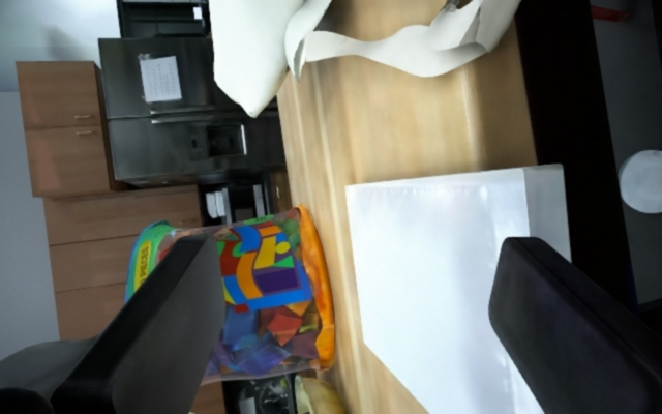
[request] To center the spot at (482, 358) on the gripper's axis, what sideways and vertical motion is required? Give it in inches. Answer in a sentence.
[reply] To face the spot at (482, 358) head-on, the hand should translate 2.6in right and 3.5in down.
[request] Tell the distance of the fingers tips to the spot at (334, 153). Give it in inches. Answer in a sentence.
[reply] Distance from the claw tips to the spot at (334, 153) is estimated at 13.6in.
[request] Let me know the depth of the spot at (482, 358). Give it in inches. Answer in a sentence.
[reply] Judging by eye, the spot at (482, 358) is 6.7in from the camera.
[request] How far does the hand have to reach forward to get level with the spot at (559, 219)? Give it in inches. Answer in a sentence.
[reply] Moving straight along its axis, the tool tip reaches the level of the spot at (559, 219) after 2.2in.
[request] Find the left/right offset of the spot at (559, 219) relative to the tips of the gripper. Give it in inches. Answer in a sentence.
[reply] The horizontal offset in the image from the tool tip to the spot at (559, 219) is 3.2in right.
